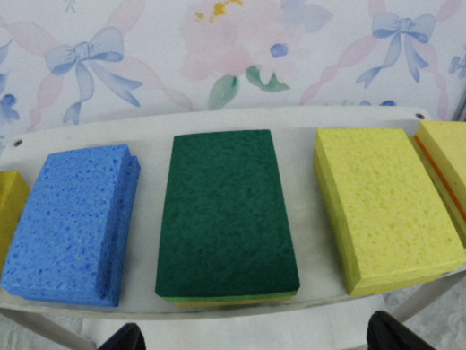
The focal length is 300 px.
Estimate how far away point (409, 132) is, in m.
0.275
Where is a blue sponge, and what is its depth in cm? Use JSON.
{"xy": [65, 250], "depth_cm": 14.9}
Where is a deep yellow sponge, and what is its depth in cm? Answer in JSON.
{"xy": [4, 222], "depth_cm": 17.6}
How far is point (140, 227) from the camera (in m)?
0.197
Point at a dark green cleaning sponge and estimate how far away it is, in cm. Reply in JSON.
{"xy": [219, 233], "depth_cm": 15.1}
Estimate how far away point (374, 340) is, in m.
0.089
